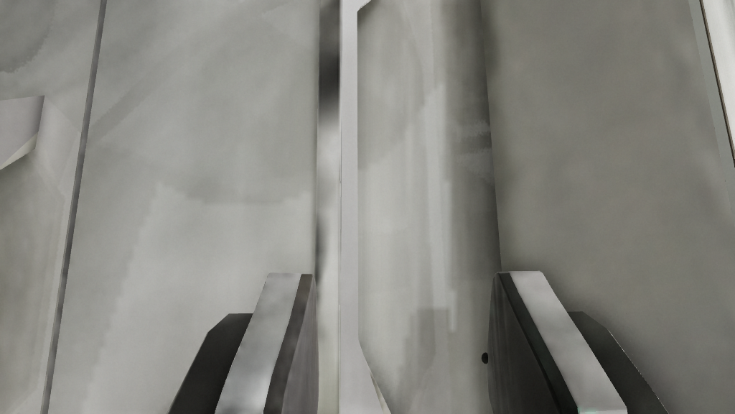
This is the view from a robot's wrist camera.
> What's the z-distance of point (80, 152) from the camera? [cm] Format: JSON
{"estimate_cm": 26.1}
> Tell which is farther away: point (390, 363) or point (583, 215). Format: JSON
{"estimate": "point (390, 363)"}
> How far are point (80, 152) and point (381, 156) from each other? [cm] Format: JSON
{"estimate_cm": 15.0}
> I want to know how far point (444, 87) is from the camera. [cm] Format: JSON
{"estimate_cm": 16.3}
> What is the Euclidean distance between point (444, 87) and point (164, 246)? [cm] Format: JSON
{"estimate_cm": 10.9}
> Point (164, 246) vs point (85, 30): is the first one farther from the camera? Format: JSON
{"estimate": false}
> Checking: how far is point (583, 215) from point (390, 363)? [cm] Format: JSON
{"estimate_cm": 6.4}
> How far does point (381, 156) lie from the point of view of this shot? [cm] Format: JSON
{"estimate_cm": 16.9}
